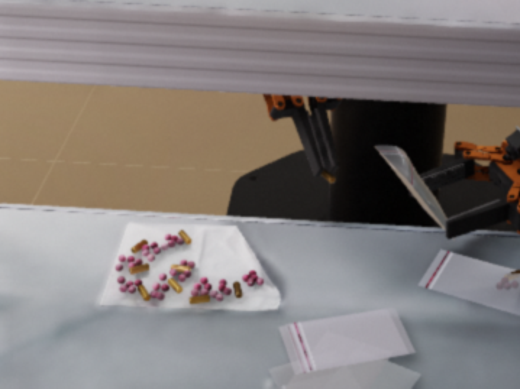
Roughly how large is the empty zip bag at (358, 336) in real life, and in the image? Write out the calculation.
Physical size ≈ 10.6 cm
Endpoints: (294, 347), (404, 329)
Size in the image = √((404 - 294)² + (347 - 329)²) = 111 px
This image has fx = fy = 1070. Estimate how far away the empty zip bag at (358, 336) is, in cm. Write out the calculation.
Depth = focal length × physical size / size in the image = 1070 × 10.6 / 111 = 102.2 cm
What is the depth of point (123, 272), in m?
1.078
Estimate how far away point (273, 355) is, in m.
0.987
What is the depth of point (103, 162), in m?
2.447
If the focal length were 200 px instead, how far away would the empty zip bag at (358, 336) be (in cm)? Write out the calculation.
Depth = focal length × physical size / size in the image = 200 × 10.6 / 111 = 19.1 cm
